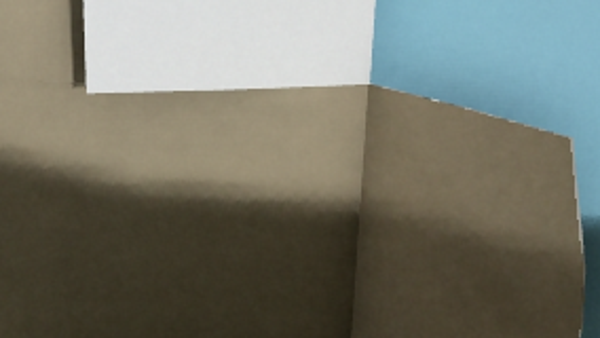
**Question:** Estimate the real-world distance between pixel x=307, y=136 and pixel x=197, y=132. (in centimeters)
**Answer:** Approximately 1.3 centimeters

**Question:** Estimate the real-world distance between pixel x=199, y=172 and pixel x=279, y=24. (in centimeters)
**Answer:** Approximately 2.1 centimeters

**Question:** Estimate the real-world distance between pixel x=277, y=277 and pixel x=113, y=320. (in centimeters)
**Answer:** Approximately 2.2 centimeters

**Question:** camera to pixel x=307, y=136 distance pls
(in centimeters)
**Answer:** Approximately 12.3 centimeters

